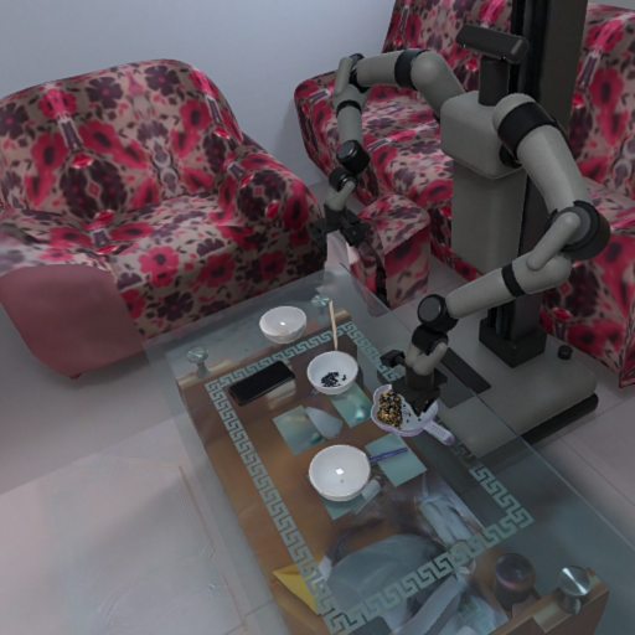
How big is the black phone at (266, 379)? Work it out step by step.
Real size ~ 15.7 cm
Edge pixels: (233, 398), (288, 368)
Size in pixels = sqrt((288 - 233)**2 + (398 - 368)**2) = 63 px
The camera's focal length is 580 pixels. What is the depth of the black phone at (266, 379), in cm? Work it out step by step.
Distance from the camera = focal length * real size / size in pixels = 580 * 15.7 / 63 = 144.5 cm
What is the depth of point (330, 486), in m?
1.169
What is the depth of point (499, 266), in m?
1.396
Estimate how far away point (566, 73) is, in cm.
121.0
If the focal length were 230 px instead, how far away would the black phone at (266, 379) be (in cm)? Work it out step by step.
Distance from the camera = focal length * real size / size in pixels = 230 * 15.7 / 63 = 57.3 cm
